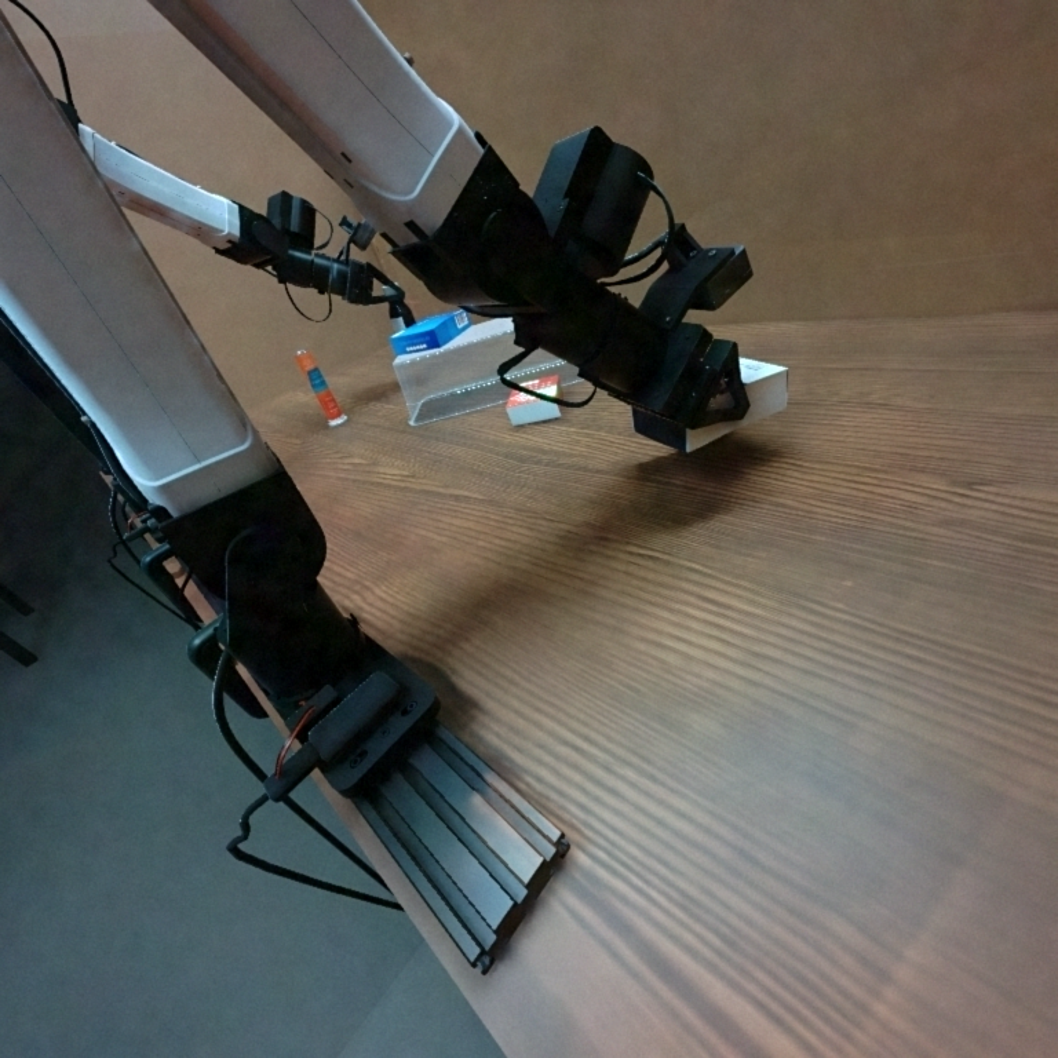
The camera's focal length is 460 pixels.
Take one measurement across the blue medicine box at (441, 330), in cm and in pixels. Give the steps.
Physical size ≈ 13.8 cm
Opposite edges: (391, 343), (471, 323)
Size in pixels = √((471 - 391)² + (343 - 323)²) = 82 px
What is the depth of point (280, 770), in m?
0.236
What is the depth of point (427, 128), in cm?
21.8
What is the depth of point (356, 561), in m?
0.476
